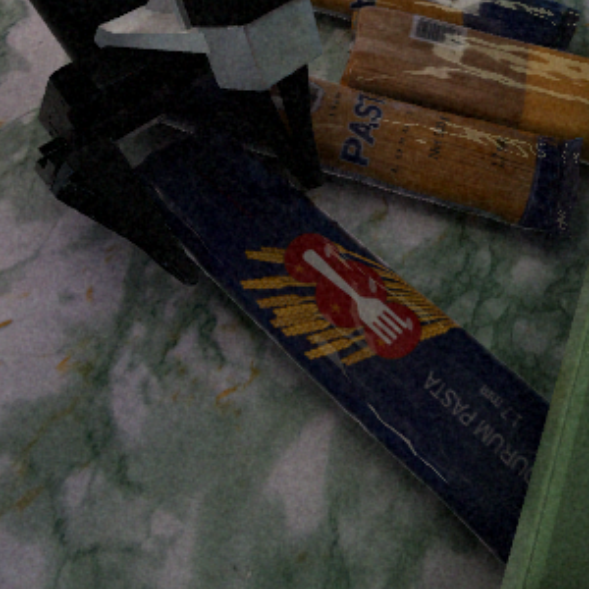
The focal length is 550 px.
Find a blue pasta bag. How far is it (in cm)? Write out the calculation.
Location: (271, 271)
Edges: (308, 376), (403, 278)
Size in pixels = sqrt((403 - 308)^2 + (376 - 278)^2) = 136 px
Real size ≈ 6.8 cm
Depth = focal length * real size / size in pixels = 550 * 6.8 / 136 = 27.5 cm
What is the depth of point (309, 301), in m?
0.261
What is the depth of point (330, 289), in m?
0.263
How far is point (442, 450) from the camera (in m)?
0.237
